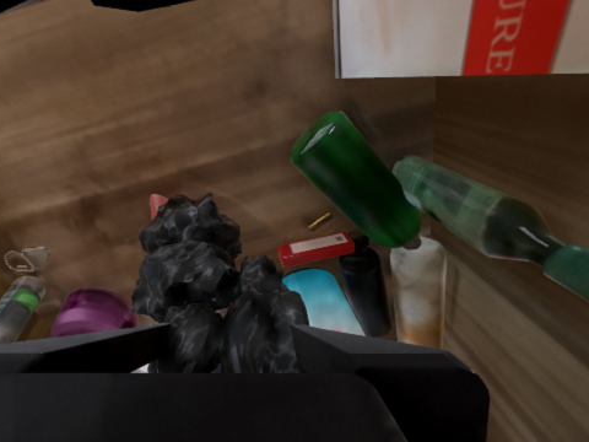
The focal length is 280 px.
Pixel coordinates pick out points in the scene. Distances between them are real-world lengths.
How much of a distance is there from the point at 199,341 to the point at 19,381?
0.202 feet

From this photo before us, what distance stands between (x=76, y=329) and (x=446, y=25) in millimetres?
286

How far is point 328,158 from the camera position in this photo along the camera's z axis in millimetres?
183

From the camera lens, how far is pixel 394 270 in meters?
0.268

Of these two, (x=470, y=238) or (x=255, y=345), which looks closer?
(x=255, y=345)

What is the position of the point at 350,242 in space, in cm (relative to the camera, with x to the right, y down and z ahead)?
(4.3, 1.8, 24.4)

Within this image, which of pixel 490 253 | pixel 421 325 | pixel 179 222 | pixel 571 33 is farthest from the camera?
pixel 421 325

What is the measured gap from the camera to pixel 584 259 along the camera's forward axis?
0.127 meters

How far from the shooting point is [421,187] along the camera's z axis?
0.655 feet

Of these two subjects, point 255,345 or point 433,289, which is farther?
point 433,289

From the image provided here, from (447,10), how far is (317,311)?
0.187 metres

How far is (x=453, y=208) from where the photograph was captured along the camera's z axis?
174mm

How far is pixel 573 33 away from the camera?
0.071m

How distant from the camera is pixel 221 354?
0.091 metres

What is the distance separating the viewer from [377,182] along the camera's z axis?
202mm

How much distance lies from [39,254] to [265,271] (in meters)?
0.211

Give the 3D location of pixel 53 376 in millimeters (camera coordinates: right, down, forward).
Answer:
(-34, 22, 35)
